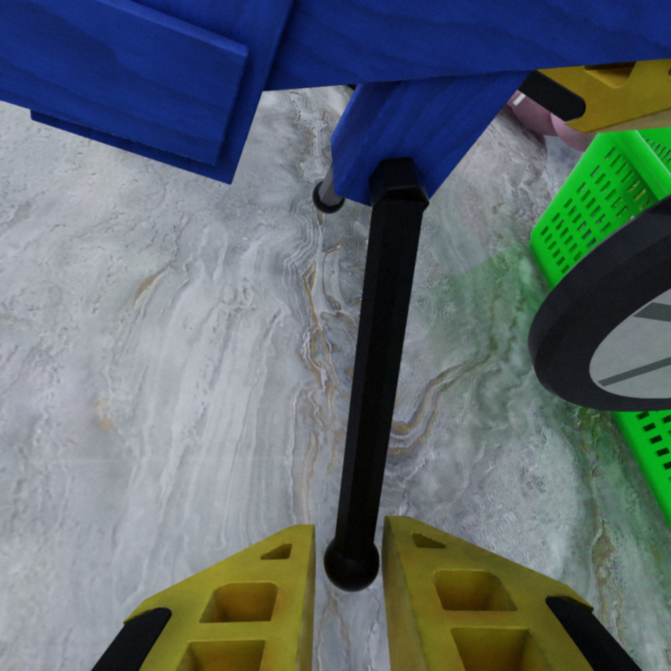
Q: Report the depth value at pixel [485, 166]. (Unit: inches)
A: Its depth is about 16.2 inches.
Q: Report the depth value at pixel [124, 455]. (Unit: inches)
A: Its depth is about 6.1 inches.
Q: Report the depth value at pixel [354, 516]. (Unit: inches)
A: Its depth is about 3.4 inches.
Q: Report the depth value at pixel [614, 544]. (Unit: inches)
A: Its depth is about 9.2 inches.
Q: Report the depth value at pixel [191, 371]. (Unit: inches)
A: Its depth is about 7.1 inches.
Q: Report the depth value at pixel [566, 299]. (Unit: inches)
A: Its depth is about 4.6 inches.
